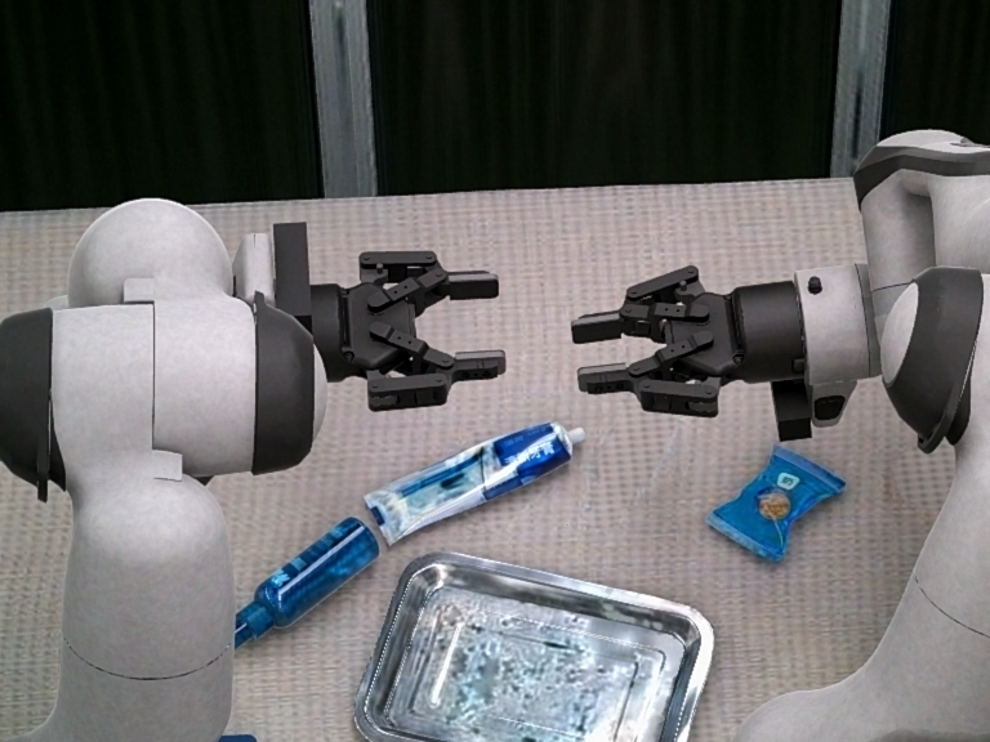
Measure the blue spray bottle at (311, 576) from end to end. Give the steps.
Actual size: about 12.8 cm
Edge pixels: (247, 626), (371, 530)
Size in pixels = sqrt((371 - 247)^2 + (626 - 530)^2) = 157 px
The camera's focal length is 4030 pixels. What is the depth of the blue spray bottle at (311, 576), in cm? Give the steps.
Depth = focal length * actual size / size in pixels = 4030 * 12.8 / 157 = 328.6 cm
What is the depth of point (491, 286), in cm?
305.7
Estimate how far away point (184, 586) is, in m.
2.48
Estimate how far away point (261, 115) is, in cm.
384.3
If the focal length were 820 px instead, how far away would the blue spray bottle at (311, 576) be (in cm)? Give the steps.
Depth = focal length * actual size / size in pixels = 820 * 12.8 / 157 = 66.9 cm
